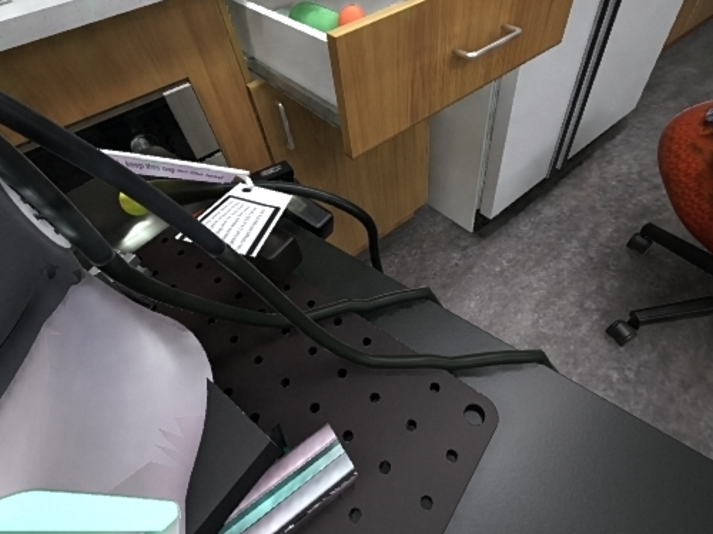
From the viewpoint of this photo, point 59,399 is 12 centimetres away.
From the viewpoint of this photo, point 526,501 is 20 centimetres away.
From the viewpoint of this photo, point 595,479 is 21 centimetres away.
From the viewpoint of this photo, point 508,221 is 130 centimetres away.
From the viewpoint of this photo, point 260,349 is 26 centimetres away.
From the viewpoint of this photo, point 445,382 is 23 centimetres away.
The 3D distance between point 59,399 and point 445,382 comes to 18 centimetres.
